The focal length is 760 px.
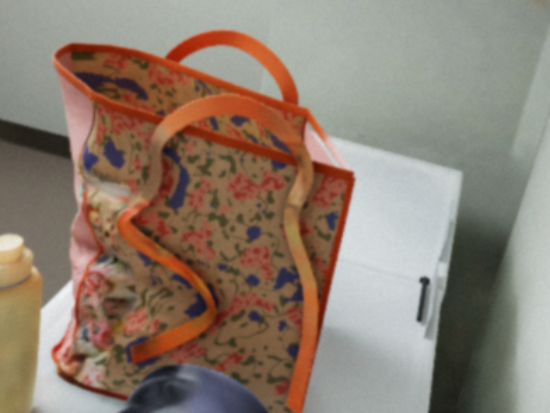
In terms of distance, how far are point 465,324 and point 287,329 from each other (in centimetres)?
152.9

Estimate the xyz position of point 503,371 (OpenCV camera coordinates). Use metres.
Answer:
(0.547, 0.395, 1.814)

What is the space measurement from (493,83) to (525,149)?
21.7cm

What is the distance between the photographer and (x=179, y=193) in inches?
40.21

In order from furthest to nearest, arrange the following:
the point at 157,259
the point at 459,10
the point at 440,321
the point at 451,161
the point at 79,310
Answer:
the point at 440,321 > the point at 451,161 > the point at 459,10 > the point at 79,310 > the point at 157,259

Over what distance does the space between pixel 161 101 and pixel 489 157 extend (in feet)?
4.07

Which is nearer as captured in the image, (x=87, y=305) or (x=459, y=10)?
(x=87, y=305)

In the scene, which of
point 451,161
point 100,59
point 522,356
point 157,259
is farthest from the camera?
point 451,161

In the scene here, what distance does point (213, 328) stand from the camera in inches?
41.60

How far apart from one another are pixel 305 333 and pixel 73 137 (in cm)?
44.1

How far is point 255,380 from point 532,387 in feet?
2.13

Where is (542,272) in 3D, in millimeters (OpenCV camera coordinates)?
(581, 143, 1629)

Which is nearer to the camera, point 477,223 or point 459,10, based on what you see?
point 459,10

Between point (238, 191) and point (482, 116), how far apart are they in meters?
1.35

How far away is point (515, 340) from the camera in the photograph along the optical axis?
1747 mm

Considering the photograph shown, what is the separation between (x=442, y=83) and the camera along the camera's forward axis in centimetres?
213.9

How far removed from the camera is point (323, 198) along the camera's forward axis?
3.122 feet

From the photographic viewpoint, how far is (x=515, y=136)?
2.14 metres

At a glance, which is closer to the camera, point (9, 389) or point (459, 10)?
point (9, 389)

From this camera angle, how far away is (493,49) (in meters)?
2.06

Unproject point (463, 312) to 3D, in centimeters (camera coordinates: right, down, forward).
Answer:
(60.4, 34.0, 241.7)

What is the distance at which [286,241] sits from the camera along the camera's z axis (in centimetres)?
99.0

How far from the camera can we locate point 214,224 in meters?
1.02
